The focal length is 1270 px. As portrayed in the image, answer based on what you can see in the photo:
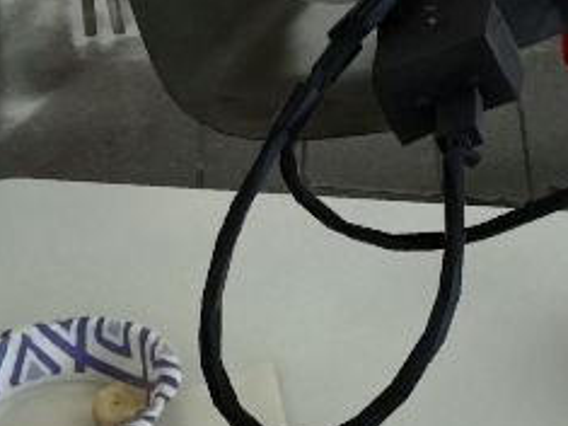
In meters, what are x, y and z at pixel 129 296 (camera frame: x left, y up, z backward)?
(0.104, -0.056, -0.876)

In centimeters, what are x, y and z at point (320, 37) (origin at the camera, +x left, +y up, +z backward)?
(-5.8, 27.9, -202.7)

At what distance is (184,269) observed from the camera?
898 millimetres

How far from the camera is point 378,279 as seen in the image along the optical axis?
858 millimetres

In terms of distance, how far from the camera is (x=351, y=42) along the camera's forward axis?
38.3 cm

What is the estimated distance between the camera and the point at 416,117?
1.204ft

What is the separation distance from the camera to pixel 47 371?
0.791 m

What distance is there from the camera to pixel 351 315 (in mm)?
825

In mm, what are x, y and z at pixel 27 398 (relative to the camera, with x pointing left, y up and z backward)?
(153, -111, -785)

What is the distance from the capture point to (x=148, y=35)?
177.7cm

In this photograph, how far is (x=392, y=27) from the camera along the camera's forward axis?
1.283 ft

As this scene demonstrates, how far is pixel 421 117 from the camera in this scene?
36.7 cm
